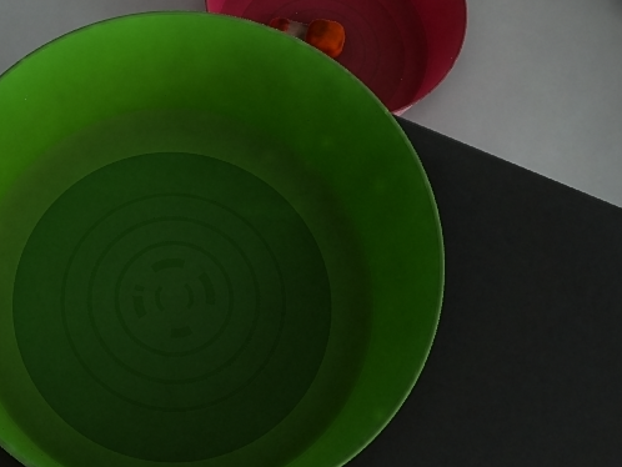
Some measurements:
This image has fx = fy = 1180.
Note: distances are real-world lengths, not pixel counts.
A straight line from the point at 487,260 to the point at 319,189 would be 0.05 m long.
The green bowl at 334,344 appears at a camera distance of 0.31 m.
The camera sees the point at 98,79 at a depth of 0.30 m.
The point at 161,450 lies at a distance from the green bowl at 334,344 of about 0.05 m.
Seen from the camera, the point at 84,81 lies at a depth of 0.30 m.
